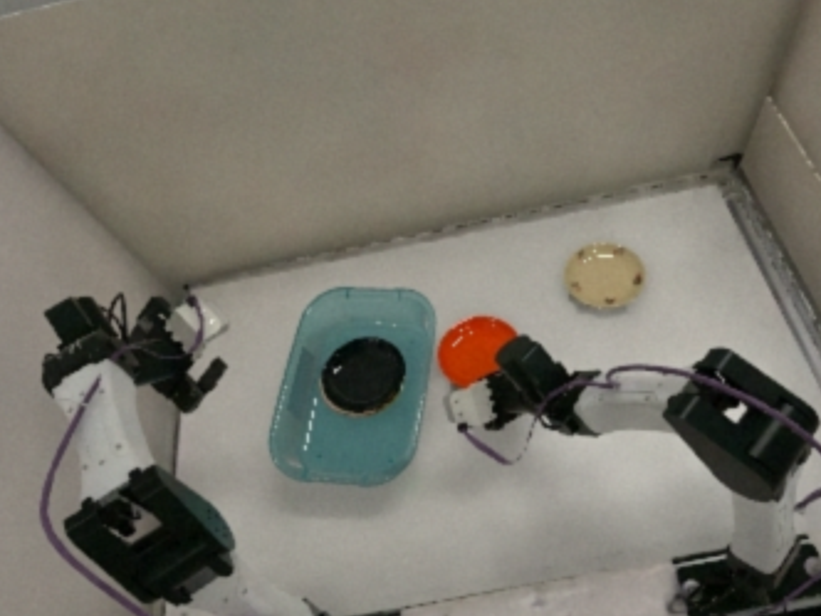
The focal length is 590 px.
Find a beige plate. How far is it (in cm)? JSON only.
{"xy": [584, 275], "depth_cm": 111.2}
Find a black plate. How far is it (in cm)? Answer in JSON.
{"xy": [377, 372], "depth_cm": 104.0}
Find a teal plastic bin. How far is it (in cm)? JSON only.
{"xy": [322, 327], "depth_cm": 109.0}
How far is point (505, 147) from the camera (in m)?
1.070
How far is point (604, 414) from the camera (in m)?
0.687
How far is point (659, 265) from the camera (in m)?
1.109
